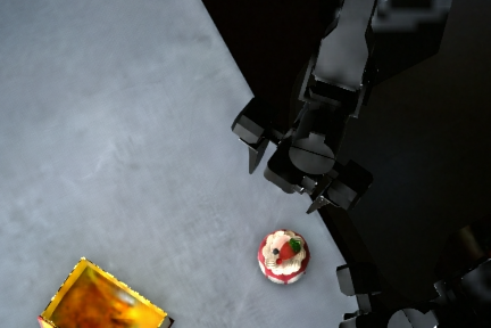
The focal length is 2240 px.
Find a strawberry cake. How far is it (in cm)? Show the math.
Location: (285, 265)
Edges: (274, 231), (293, 281)
Apparent size = sqrt((293 - 274)^2 + (281 - 231)^2) = 53 px
Real size: about 7.4 cm
Distance = focal length * real size / apparent size = 2240 * 7.4 / 53 = 312.8 cm
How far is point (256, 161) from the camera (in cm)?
288.7
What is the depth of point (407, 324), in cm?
256.5
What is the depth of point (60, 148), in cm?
301.1
